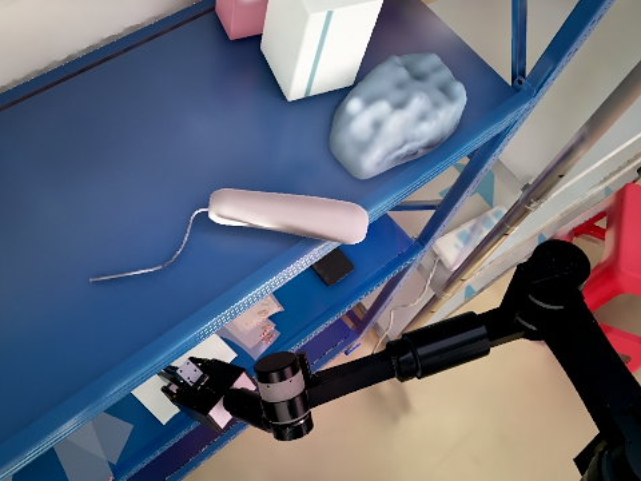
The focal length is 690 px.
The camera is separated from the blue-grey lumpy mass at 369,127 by 35.6 inches.
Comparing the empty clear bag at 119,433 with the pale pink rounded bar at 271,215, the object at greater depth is the empty clear bag.
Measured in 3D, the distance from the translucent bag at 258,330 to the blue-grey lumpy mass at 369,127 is 20.7 inches.
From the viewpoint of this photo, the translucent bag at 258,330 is 50.7 inches away.
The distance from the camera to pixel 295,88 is 36.2 inches.
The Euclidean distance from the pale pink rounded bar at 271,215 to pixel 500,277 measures 61.1 inches.
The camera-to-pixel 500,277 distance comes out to 87.1 inches.
